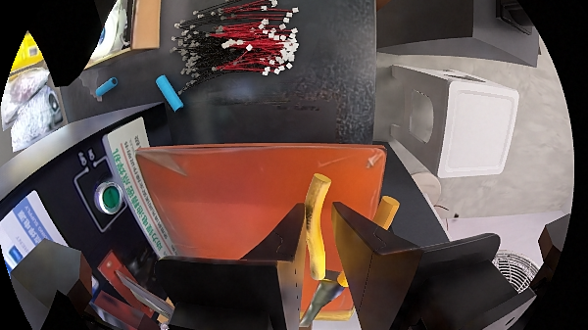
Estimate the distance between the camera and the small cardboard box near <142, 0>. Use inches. The small cardboard box near <142, 0> sits about 5 inches away.
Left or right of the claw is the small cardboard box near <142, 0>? Should be left.
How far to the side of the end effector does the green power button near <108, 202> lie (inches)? 7 inches left to line up with the green power button near <108, 202>.
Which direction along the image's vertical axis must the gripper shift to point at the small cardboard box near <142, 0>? Go up.
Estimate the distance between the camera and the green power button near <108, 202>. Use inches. I'd say 5 inches.
